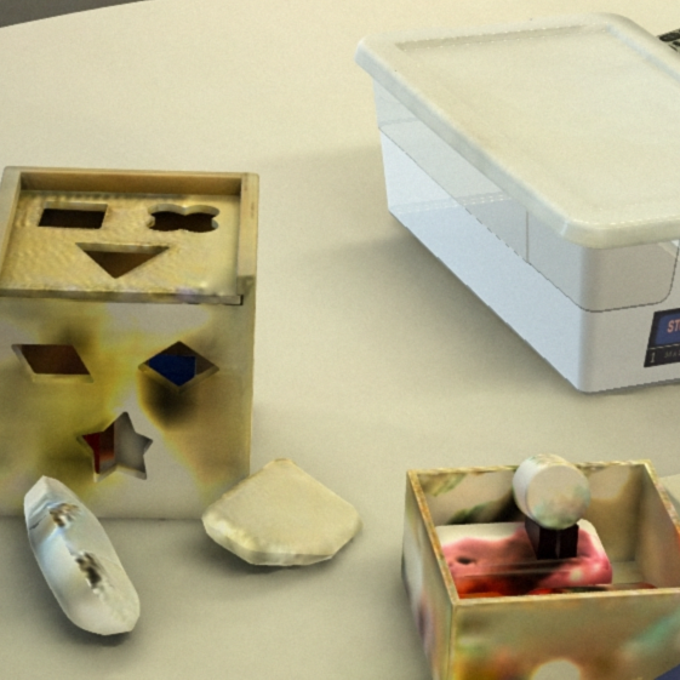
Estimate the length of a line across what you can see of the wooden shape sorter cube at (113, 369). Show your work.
Physical size ≈ 19.6 cm
Endpoints: (110, 517), (119, 168)
Apparent size = √((119 - 110)² + (517 - 168)²) = 349 px
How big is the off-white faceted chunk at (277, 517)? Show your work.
Physical size ≈ 5.9 cm
Endpoints: (242, 480), (318, 561)
Apparent size = √((318 - 242)² + (561 - 480)²) = 111 px
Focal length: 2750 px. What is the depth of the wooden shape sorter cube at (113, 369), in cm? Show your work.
Distance = focal length · physical size / apparent size = 2750 · 19.6 / 349 = 154.4 cm
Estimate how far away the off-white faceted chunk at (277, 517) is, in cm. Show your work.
Distance = focal length · physical size / apparent size = 2750 · 5.9 / 111 = 146.2 cm
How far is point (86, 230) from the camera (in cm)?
146.7
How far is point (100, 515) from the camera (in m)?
1.448
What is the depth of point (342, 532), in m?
1.439
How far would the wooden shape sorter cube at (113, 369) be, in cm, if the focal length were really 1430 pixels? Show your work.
Distance = focal length · physical size / apparent size = 1430 · 19.6 / 349 = 80.3 cm
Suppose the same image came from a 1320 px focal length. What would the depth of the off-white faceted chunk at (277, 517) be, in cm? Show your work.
Distance = focal length · physical size / apparent size = 1320 · 5.9 / 111 = 70.2 cm
